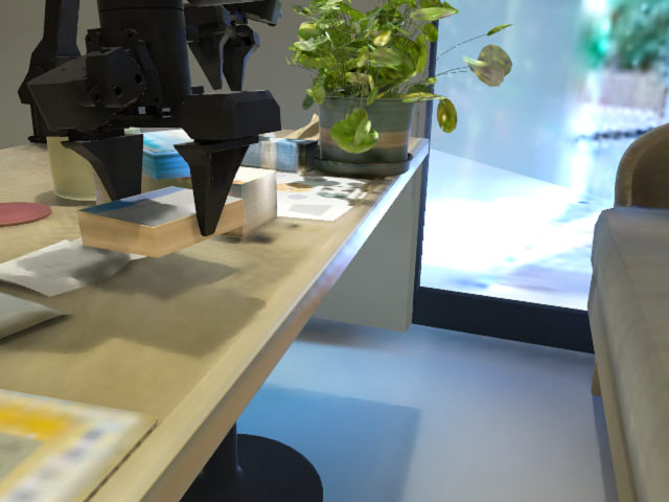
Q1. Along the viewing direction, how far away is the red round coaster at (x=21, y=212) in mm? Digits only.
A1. 637

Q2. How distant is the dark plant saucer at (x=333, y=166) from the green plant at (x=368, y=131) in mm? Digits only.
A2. 172

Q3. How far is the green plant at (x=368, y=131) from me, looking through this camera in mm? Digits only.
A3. 705

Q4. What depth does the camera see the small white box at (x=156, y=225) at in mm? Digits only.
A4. 422

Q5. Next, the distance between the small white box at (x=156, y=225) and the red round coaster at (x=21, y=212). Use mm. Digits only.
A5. 292

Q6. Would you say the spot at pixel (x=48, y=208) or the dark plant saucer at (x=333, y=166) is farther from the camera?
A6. dark plant saucer at (x=333, y=166)

